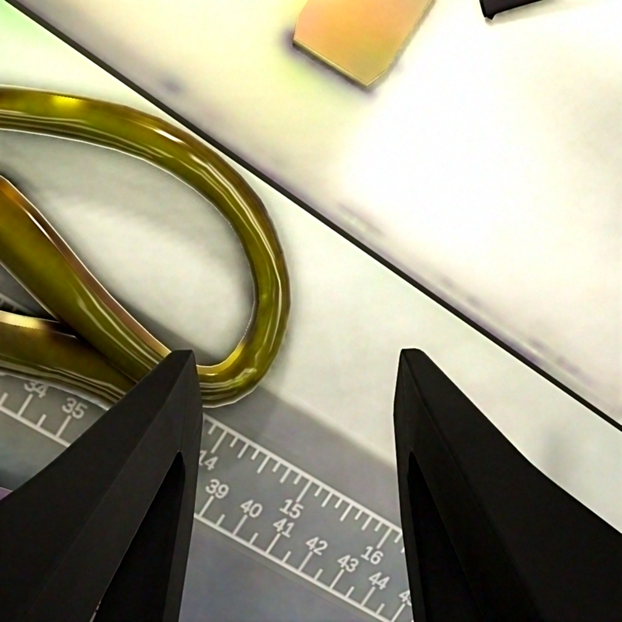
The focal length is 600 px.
Relative to the camera, the yellow handled scissors at pixel (x=182, y=156) sit at a depth of 12.9cm.
The camera's distance to the spot at (x=605, y=291) comes out to 15.5cm.
The spot at (x=172, y=486) and the spot at (x=596, y=325) differ in depth, and the closer of them is the spot at (x=172, y=486).
From the look of it, the spot at (x=406, y=229) is 14.7cm from the camera.
Between the spot at (x=2, y=507) and the spot at (x=266, y=250), the object deeper in the scene is the spot at (x=266, y=250).
A straight line from the spot at (x=406, y=229) to the yellow handled scissors at pixel (x=182, y=156) would be 5.6cm long.
The spot at (x=112, y=126) is at a depth of 12.7cm.
Straight-line distance, the spot at (x=172, y=486) to the spot at (x=2, y=507): 3.2cm.
